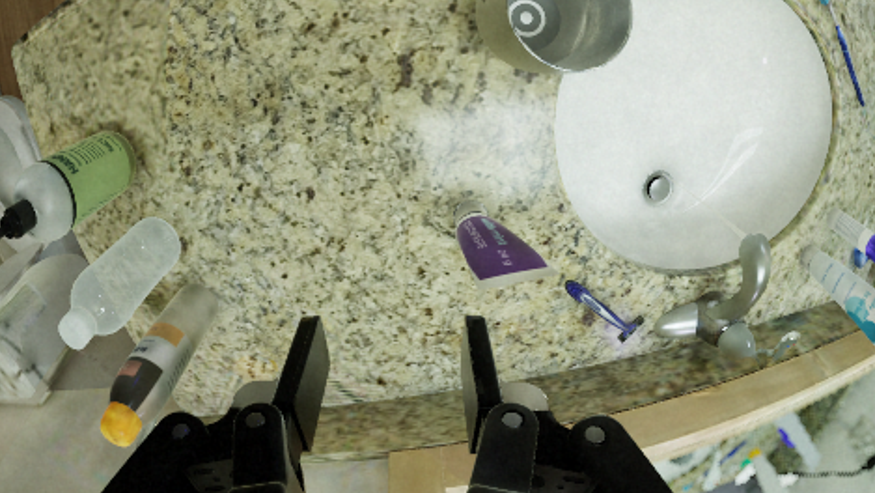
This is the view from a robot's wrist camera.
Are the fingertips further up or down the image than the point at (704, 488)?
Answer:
In the image, the fingertips appear further up.
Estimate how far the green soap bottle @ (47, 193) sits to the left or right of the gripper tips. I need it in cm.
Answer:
From here, 26.8 cm left.
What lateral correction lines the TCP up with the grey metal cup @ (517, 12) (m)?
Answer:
Just about 0.084 m right.
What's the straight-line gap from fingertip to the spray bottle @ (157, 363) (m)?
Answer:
Close to 0.277 m.
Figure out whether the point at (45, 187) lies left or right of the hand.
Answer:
Pretty sure it's left.
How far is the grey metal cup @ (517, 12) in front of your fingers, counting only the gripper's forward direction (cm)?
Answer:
23.0 cm.
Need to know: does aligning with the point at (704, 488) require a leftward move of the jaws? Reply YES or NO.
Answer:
NO
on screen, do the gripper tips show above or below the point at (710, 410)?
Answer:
In the photo, the gripper tips are above the point at (710, 410).
